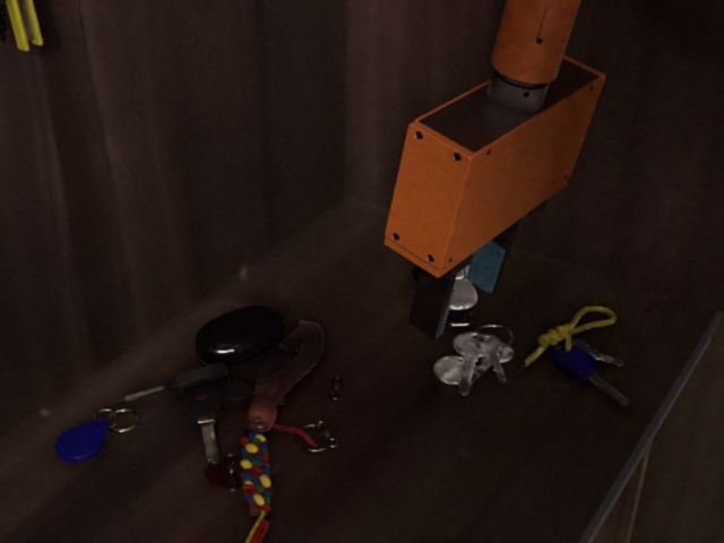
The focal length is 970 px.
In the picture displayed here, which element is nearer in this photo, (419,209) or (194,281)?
(419,209)

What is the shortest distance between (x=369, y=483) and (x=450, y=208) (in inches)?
7.18

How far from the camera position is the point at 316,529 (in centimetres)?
57.3

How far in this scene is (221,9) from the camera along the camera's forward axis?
69.7 centimetres

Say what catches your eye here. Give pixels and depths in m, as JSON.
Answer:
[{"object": "keys", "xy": [568, 361], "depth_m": 0.700}, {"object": "multicolored braided strap", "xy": [257, 468], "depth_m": 0.603}, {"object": "blue key fob", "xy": [88, 439], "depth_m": 0.629}, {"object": "black car key fob", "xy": [260, 327], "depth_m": 0.709}]

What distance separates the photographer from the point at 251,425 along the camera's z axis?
636 millimetres

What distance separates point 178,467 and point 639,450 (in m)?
0.299

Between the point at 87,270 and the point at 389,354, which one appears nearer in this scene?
the point at 87,270

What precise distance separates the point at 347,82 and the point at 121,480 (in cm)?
42.3

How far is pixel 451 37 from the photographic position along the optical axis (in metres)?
0.797

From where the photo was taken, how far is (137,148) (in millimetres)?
666

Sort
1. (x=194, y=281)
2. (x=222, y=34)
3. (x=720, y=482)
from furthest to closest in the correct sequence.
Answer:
(x=720, y=482), (x=194, y=281), (x=222, y=34)

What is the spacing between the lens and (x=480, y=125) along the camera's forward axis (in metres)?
0.555

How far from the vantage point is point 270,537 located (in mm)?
568

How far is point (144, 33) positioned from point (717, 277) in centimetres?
46.8

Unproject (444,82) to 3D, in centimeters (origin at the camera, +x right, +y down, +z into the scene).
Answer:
(6.9, -16.0, 82.0)

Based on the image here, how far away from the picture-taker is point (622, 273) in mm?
807

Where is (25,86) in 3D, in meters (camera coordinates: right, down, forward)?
(-0.198, -0.109, 0.570)
